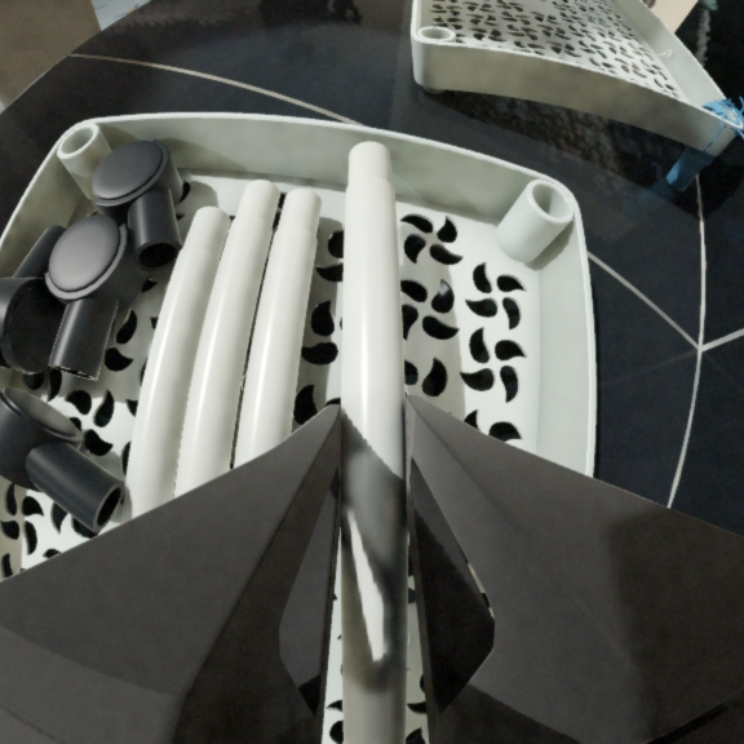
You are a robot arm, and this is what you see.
Counting only the direction the gripper points, the white perforated tray at pixel column 463, row 66 is ahead of the jaw tips by 124 mm.
Laterally, the white perforated tray at pixel column 463, row 66 lies away from the gripper tips by 46 mm right.
Only counting the approach direction, the black castor at pixel column 96, row 240 is forward of the fingertip plane by 32 mm.
